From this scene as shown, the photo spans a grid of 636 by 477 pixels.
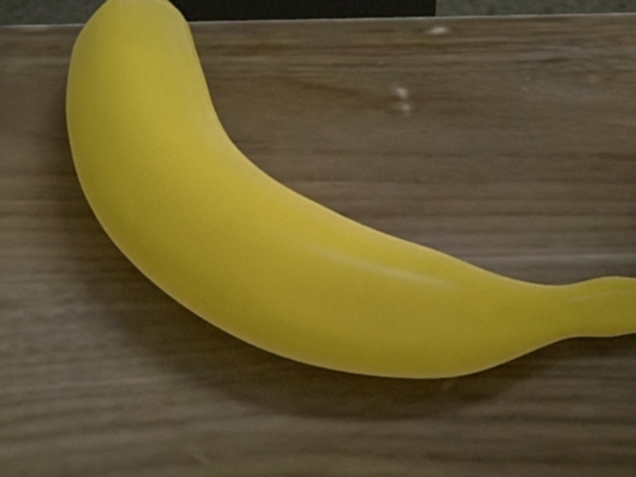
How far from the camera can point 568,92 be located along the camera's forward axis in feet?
1.605

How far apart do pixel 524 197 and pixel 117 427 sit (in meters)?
0.125

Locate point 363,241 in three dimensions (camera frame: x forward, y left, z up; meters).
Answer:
(0.390, -0.010, -0.001)

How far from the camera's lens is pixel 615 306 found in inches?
15.98

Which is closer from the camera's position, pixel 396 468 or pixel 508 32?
pixel 396 468

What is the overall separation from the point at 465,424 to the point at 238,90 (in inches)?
5.39

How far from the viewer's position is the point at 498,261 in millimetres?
436

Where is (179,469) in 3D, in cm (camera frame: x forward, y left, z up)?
(38.5, 3.0, -5.0)

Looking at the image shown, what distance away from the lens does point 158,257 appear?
0.402 meters

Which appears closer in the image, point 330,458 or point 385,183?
point 330,458

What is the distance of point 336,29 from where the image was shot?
513mm

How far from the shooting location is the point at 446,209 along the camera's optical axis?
0.451 m

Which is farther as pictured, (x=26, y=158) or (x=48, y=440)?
(x=26, y=158)

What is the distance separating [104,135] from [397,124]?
91 mm

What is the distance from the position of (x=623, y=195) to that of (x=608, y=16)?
0.269 ft

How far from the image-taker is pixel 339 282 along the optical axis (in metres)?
0.384

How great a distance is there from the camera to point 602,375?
406 millimetres
